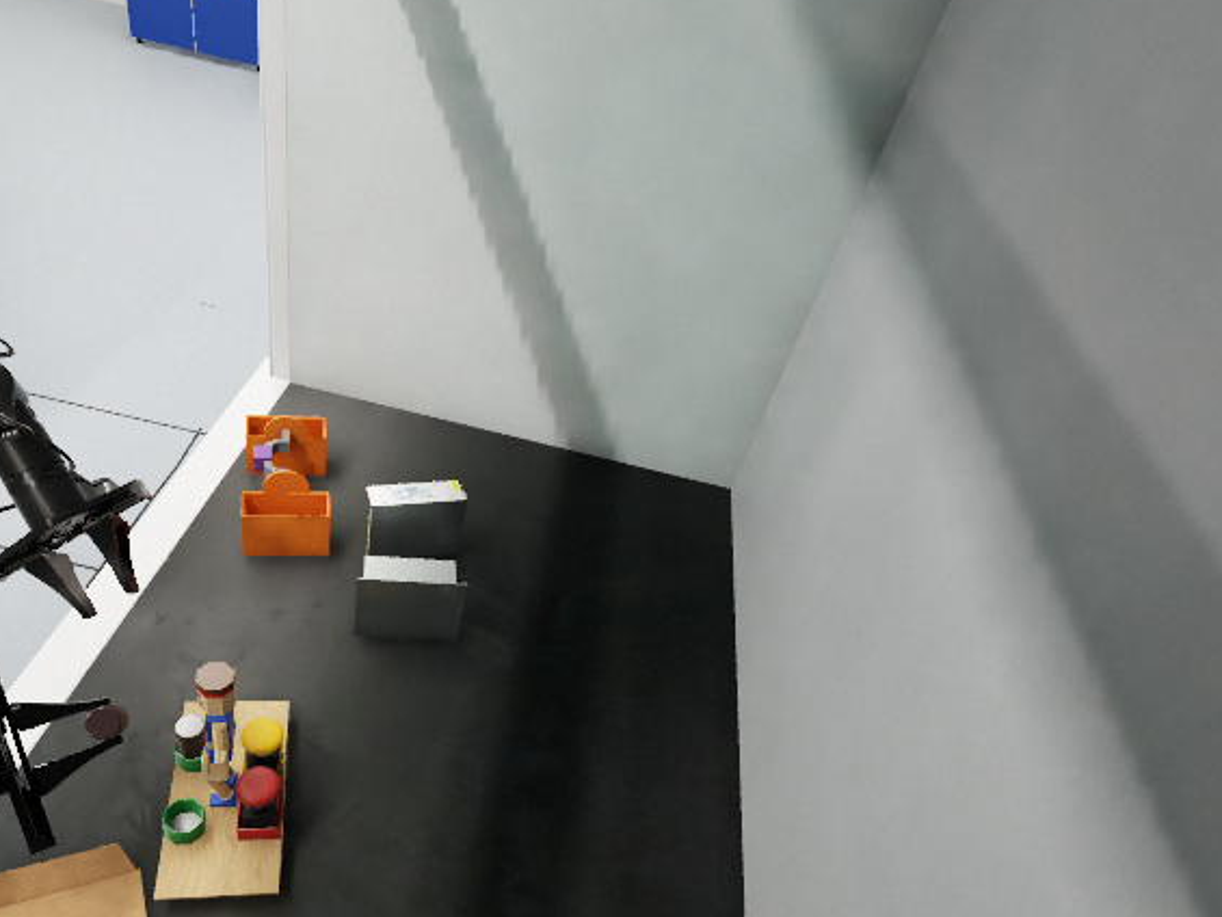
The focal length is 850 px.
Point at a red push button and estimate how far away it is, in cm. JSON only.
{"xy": [262, 781], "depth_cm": 77.8}
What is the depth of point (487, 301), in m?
1.24
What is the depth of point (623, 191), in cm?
110.5
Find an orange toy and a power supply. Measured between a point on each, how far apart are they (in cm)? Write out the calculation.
Orange toy: pixel (284, 440), depth ≈ 115.4 cm
Power supply: pixel (394, 593), depth ≈ 99.0 cm
Gap in the image plane ≈ 26.7 cm
Depth gap = 115.4 − 99.0 = 16.4 cm
Distance = √(gap in the image plane² + depth gap²) = √(26.7² + 16.4²) = 31.3 cm
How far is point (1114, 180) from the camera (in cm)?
53.5
